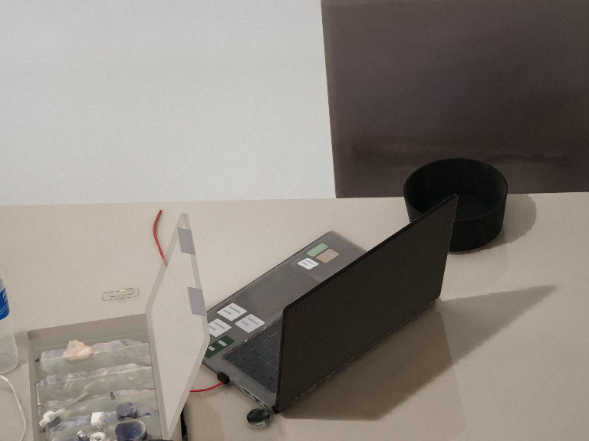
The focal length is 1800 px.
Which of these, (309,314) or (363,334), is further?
(363,334)

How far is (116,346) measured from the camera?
2.56 metres

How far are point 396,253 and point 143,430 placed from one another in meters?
0.41

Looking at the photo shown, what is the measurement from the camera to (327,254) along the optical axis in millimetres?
2683

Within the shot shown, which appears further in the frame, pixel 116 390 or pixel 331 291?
pixel 116 390

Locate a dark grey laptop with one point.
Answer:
(266, 330)

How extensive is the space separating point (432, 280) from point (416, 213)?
0.509ft

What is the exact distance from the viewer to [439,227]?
2.45 meters

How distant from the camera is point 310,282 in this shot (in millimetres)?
2637

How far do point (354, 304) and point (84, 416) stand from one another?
0.40 metres

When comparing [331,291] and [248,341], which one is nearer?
[331,291]

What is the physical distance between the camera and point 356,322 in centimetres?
244.5

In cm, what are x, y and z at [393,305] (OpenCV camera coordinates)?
(13.8, 11.7, 249.7)

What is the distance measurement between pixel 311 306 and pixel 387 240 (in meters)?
0.14

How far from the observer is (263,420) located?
2.43 m

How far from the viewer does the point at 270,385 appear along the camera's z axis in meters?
2.48

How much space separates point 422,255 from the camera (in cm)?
246.6

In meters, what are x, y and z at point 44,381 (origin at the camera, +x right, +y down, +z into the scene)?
(-0.350, 0.226, 2.523)
